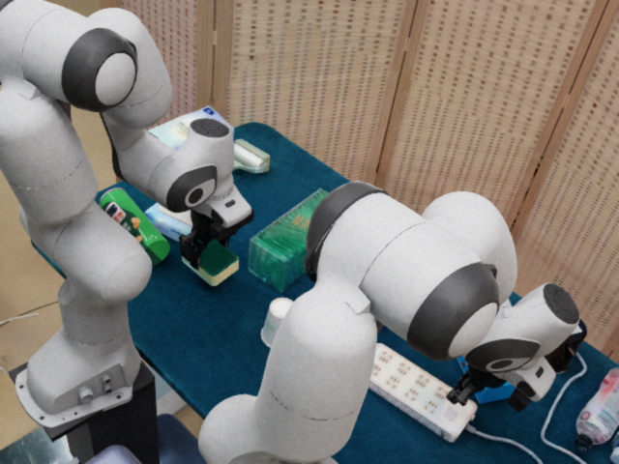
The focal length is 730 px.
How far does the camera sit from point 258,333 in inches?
58.07

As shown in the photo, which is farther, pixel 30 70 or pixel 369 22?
pixel 369 22

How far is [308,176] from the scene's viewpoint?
1.859 m

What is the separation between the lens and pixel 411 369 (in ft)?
4.649

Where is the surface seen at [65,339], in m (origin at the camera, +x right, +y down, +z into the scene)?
(-0.423, 0.187, 1.260)

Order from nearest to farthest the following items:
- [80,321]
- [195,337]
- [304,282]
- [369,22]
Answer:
[80,321]
[195,337]
[304,282]
[369,22]

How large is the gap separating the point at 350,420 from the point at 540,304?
0.419m

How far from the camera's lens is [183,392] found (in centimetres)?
135.9

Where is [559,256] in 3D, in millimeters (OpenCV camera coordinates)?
(737, 73, 2146)

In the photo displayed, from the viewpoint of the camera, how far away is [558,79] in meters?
1.943

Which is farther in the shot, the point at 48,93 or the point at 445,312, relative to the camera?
the point at 48,93

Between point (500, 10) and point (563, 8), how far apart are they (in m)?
0.159

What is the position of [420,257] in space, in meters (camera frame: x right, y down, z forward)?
(0.104, 0.024, 0.686)

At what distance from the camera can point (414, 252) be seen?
690 mm

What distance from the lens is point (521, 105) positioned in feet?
6.682

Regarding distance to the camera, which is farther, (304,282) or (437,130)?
(437,130)

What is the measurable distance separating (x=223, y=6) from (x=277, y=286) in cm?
81.8

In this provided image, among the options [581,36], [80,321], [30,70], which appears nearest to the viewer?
[30,70]

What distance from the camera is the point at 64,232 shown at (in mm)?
1091

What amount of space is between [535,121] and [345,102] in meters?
0.556

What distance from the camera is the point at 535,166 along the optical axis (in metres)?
2.115

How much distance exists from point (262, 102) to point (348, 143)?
32.5cm

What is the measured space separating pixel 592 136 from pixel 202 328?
115.5 centimetres
